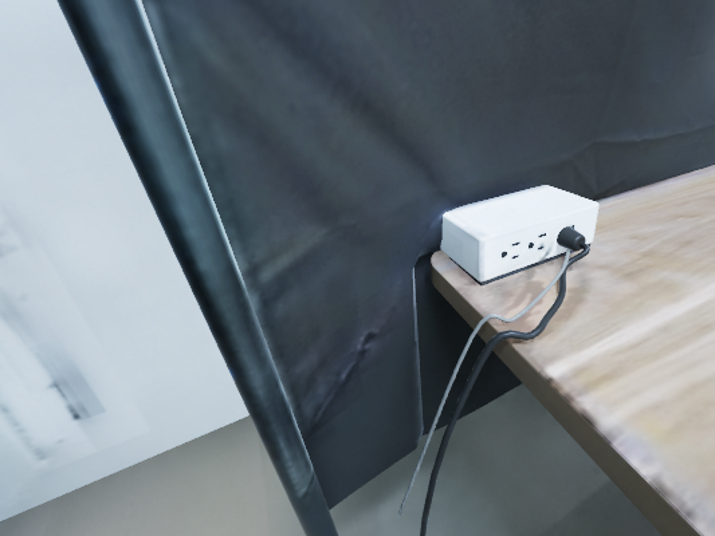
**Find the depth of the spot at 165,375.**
around 1.130 meters

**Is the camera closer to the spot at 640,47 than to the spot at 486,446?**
yes

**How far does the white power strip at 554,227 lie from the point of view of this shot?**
around 0.292 meters

